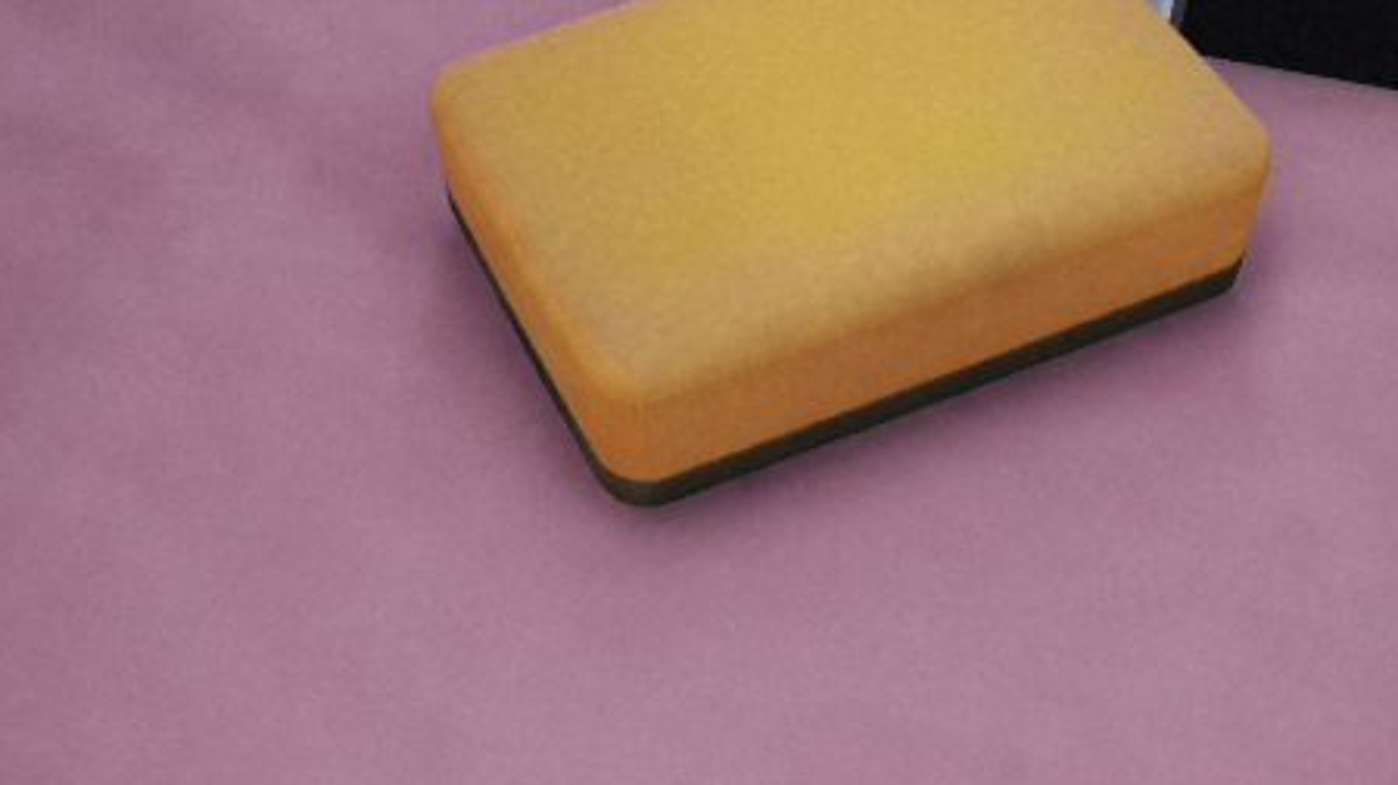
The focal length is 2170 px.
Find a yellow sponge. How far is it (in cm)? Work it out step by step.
Location: (1066, 172)
Endpoints: (501, 304), (1188, 46)
Apparent size = √((1188 − 501)² + (304 − 46)²) = 734 px
Actual size ≈ 11.0 cm
Distance = focal length × actual size ÷ apparent size = 2170 × 11.0 ÷ 734 = 32.5 cm
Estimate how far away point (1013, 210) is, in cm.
30.3
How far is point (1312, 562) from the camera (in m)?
0.300
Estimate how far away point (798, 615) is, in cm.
29.7
